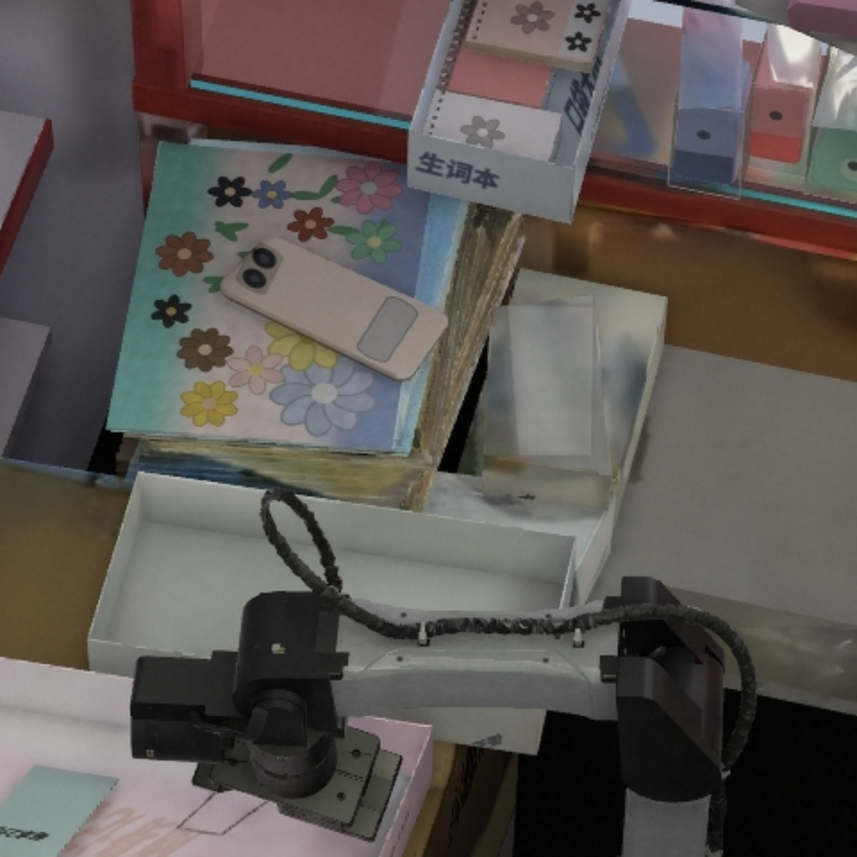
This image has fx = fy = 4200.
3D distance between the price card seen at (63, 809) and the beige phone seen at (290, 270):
0.5 m
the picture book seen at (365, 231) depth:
3.2 m
